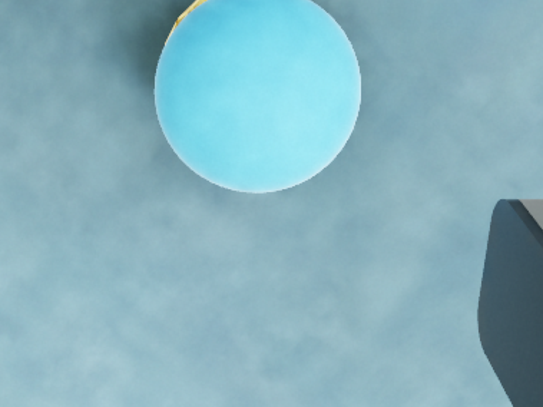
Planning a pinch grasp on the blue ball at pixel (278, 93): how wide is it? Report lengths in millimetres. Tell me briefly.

To fit around the blue ball at pixel (278, 93), the fingers should spread 48 millimetres.

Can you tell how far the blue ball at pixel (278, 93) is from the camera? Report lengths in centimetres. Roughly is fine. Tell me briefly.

The blue ball at pixel (278, 93) has a depth from the camera of 23 centimetres.

